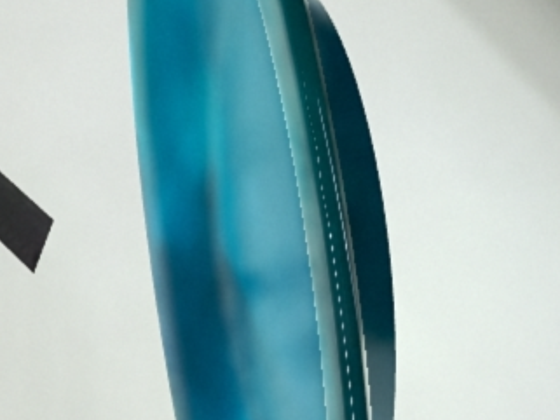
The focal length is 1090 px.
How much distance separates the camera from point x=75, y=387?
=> 333 millimetres
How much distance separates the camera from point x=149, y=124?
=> 150 millimetres
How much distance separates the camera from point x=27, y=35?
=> 304 millimetres
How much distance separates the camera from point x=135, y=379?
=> 325 millimetres
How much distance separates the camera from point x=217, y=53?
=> 128 millimetres
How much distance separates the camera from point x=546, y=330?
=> 273 millimetres
